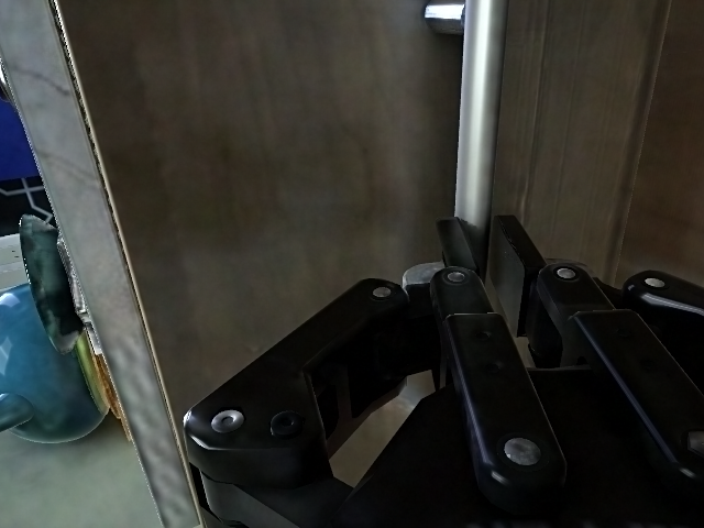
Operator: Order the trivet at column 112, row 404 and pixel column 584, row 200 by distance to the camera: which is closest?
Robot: Pixel column 584, row 200 is in front.
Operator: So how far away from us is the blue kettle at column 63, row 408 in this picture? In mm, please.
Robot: I'd estimate 616mm.
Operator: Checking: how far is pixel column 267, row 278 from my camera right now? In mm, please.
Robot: That's 172mm.
